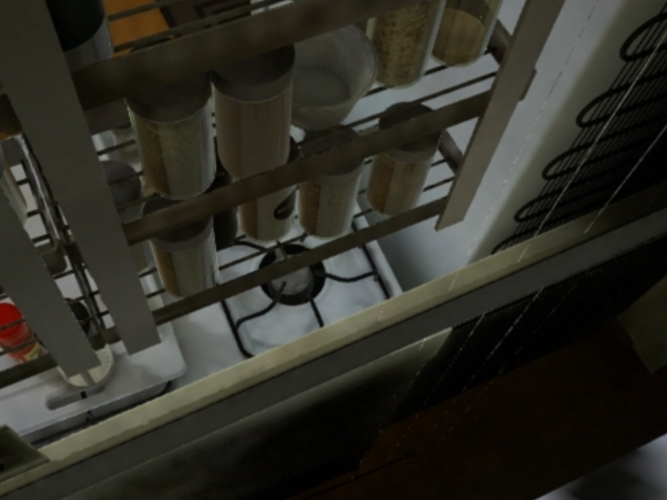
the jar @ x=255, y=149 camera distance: 424 millimetres
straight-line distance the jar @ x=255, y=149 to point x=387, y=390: 817 millimetres
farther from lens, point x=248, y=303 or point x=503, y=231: point x=248, y=303
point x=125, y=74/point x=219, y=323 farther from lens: point x=219, y=323
